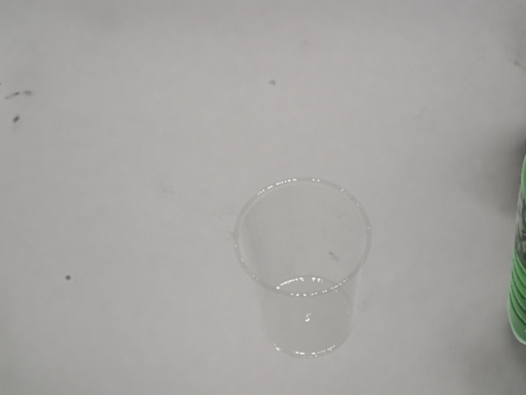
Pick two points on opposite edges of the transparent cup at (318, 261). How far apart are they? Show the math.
Actual span ≈ 6.9 cm
Opposite edges: (250, 286), (371, 243)
Span in pixels = √((371 − 250)² + (286 − 243)²) = 128 px
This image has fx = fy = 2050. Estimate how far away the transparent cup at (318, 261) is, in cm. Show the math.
Distance from the camera = focal length × actual span / span in pixels = 2050 × 6.9 / 128 = 110.5 cm
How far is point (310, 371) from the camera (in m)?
1.147
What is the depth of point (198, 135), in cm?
123.3
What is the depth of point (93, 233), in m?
1.201
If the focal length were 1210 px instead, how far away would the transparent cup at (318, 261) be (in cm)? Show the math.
Distance from the camera = focal length × actual span / span in pixels = 1210 × 6.9 / 128 = 65.2 cm
